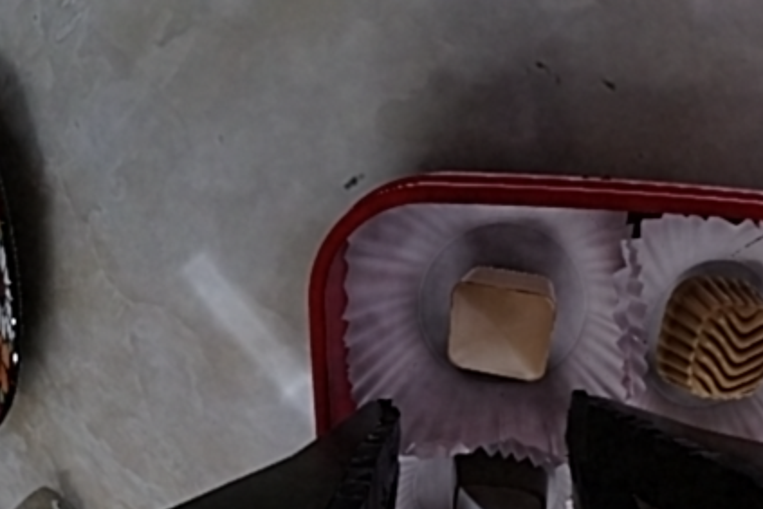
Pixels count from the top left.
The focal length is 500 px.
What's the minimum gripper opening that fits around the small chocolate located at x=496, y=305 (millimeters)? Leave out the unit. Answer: 23
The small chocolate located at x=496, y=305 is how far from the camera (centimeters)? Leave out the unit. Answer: 10.8
